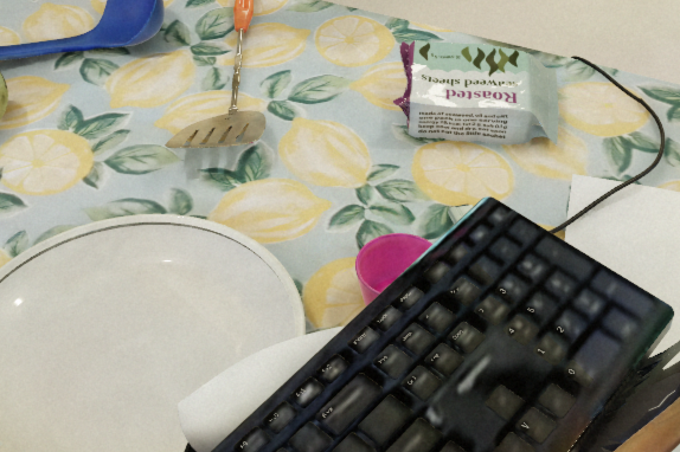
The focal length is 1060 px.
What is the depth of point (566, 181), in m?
0.82
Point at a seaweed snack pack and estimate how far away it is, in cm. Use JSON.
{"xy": [502, 107], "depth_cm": 83.1}
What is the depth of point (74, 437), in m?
0.62
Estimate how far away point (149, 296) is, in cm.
70.5
